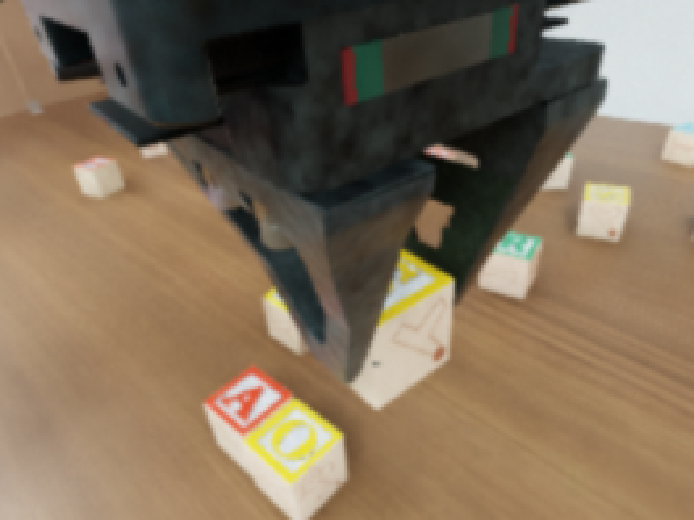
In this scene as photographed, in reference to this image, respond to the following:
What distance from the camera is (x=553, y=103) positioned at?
0.085 meters

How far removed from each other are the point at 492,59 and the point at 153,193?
1.536ft

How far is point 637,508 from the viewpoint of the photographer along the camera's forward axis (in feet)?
0.630

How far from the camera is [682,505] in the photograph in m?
0.192

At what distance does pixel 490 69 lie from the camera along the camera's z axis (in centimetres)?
7.1

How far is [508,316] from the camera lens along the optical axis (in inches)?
11.56

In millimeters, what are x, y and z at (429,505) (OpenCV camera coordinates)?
(34, 103, 198)

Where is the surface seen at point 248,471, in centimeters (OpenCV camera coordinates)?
(-4.4, 9.6, 21.3)

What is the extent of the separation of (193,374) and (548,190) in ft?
1.100

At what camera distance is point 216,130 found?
78 millimetres

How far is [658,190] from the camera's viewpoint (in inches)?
16.42

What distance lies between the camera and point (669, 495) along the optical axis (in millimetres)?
196

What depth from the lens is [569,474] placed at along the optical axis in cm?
20.6

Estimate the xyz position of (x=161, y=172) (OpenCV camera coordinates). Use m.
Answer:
(-0.204, -0.096, 0.530)
